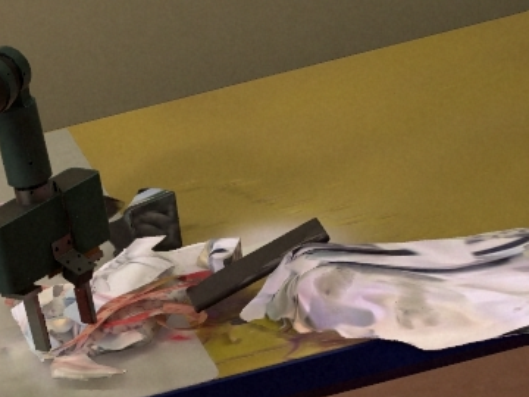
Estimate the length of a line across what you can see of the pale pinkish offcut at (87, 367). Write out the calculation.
Physical size ≈ 7.0 cm
Endpoints: (51, 367), (116, 367)
Size in pixels = 116 - 51 = 65 px
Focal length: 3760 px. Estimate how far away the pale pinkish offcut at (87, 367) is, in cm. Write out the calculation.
Distance = focal length · physical size / size in pixels = 3760 · 7.0 / 65 = 404.9 cm
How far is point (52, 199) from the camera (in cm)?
379.2
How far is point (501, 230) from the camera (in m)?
4.007
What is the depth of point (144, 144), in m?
4.511
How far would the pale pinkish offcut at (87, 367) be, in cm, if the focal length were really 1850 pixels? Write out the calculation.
Distance = focal length · physical size / size in pixels = 1850 · 7.0 / 65 = 199.2 cm
